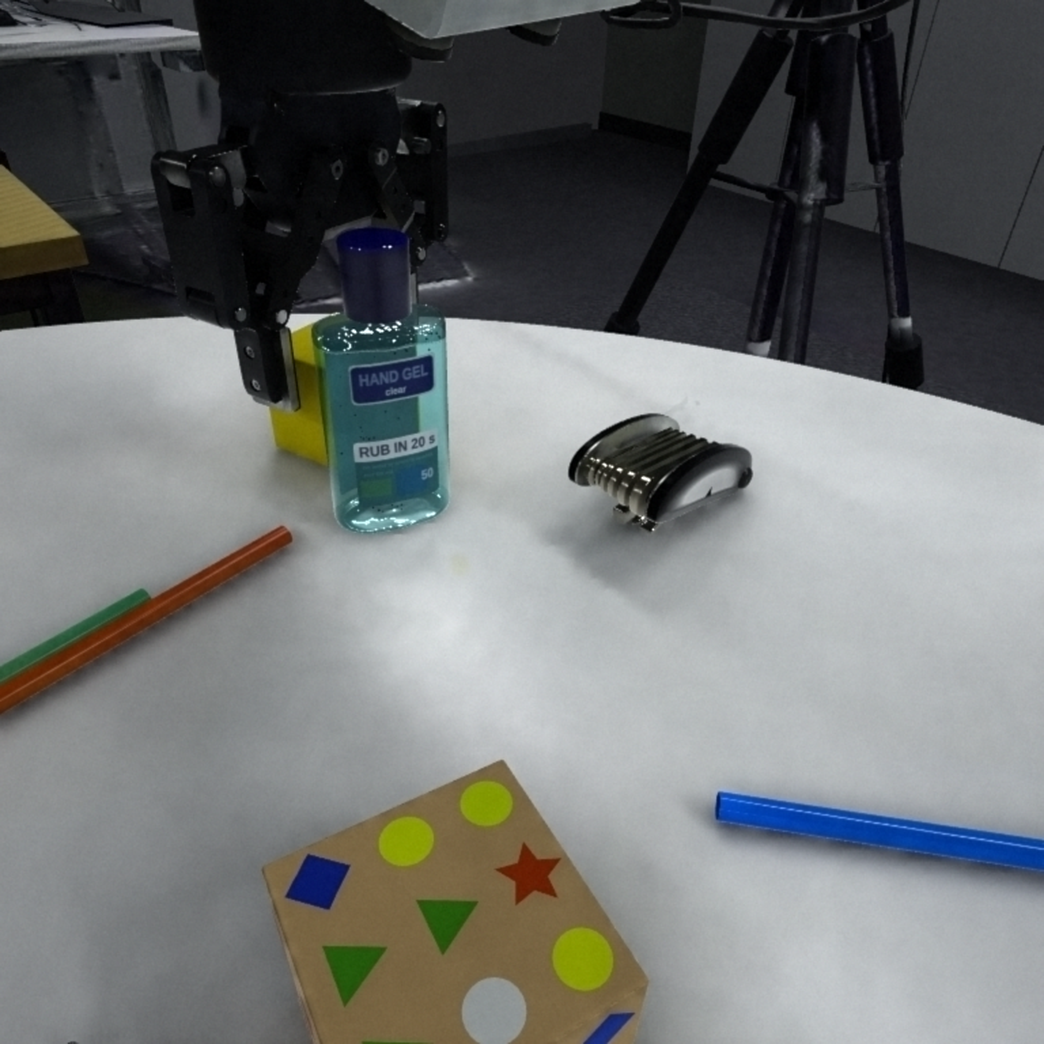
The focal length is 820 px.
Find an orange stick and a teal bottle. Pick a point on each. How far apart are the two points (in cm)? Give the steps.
Orange stick: at (252, 556), depth ≈ 30.9 cm
Teal bottle: at (371, 370), depth ≈ 28.8 cm
Difference in the image plane ≈ 8.3 cm
Depth difference = 30.9 - 28.8 = 2.1 cm
Distance = sqrt(difference in the image plane^2 + depth difference^2) = sqrt(8.3^2 + 2.1^2) = 8.6 cm
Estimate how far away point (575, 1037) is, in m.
0.14
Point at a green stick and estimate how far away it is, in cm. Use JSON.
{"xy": [94, 624], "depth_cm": 27.5}
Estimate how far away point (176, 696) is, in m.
0.26
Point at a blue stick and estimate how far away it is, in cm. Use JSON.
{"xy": [770, 817], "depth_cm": 22.3}
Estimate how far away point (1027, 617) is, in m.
0.30
